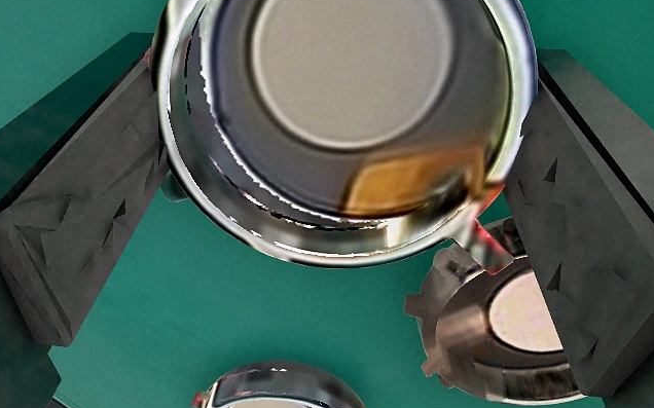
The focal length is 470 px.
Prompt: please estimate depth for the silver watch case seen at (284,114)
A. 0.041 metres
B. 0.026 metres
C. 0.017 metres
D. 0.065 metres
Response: D.

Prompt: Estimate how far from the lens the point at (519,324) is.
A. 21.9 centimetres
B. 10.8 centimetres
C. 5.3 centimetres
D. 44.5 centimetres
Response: B.

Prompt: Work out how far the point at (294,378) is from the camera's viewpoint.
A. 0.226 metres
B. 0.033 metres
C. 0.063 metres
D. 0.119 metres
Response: D.

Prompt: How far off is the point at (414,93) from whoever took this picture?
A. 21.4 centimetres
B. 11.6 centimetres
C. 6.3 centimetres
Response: C.

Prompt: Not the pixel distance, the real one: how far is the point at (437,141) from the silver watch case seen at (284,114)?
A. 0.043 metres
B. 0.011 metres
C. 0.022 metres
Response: C.

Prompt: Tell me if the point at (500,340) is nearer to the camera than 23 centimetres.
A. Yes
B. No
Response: A.

